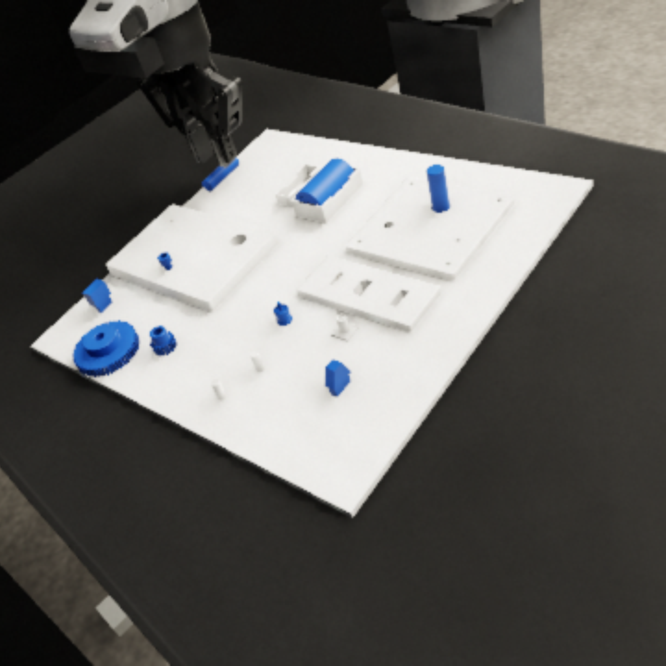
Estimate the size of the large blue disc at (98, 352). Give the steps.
True size ~ 6.1 cm
Edges: (75, 364), (136, 334)
Apparent size = sqrt((136 - 75)**2 + (364 - 334)**2) = 68 px
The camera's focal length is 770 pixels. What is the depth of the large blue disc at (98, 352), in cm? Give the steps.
Depth = focal length * true size / apparent size = 770 * 6.1 / 68 = 69.1 cm
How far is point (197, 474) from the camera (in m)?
0.590
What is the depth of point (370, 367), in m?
0.605
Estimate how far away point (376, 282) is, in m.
0.660
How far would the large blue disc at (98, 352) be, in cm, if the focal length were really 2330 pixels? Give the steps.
Depth = focal length * true size / apparent size = 2330 * 6.1 / 68 = 209.0 cm
